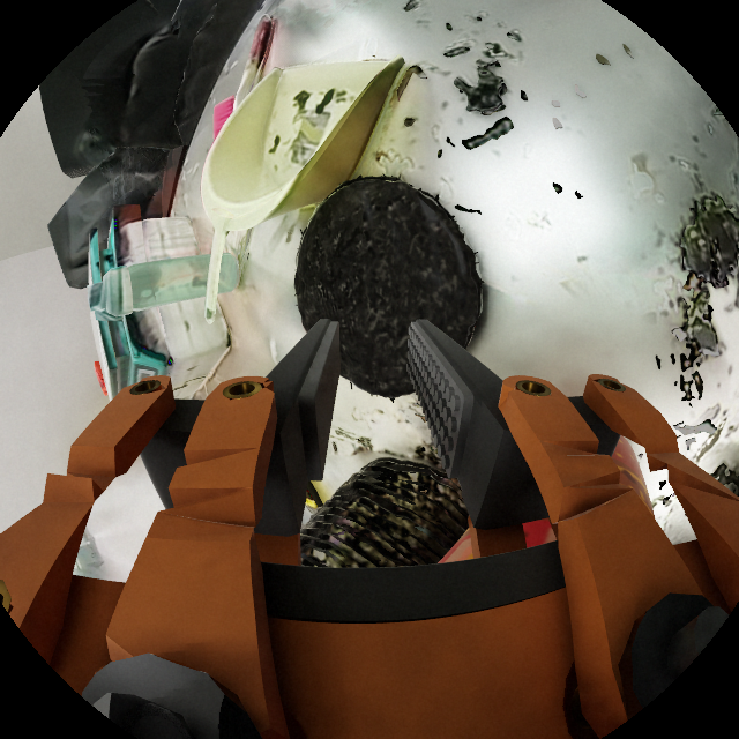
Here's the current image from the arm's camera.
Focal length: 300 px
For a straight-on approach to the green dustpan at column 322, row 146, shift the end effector 4cm to the left and 13cm up.
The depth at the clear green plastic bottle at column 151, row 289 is 32cm.
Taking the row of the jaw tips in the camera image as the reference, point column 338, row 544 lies below it.
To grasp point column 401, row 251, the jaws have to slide right.
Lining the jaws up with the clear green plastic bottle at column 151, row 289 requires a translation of 29cm to the left and 2cm up.
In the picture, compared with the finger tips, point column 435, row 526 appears lower.
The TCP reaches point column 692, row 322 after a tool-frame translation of 23cm to the right, 2cm up and 1cm forward.
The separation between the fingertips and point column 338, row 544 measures 19cm.
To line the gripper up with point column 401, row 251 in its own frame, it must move 4cm up.
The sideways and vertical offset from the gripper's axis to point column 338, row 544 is 3cm to the left and 18cm down.
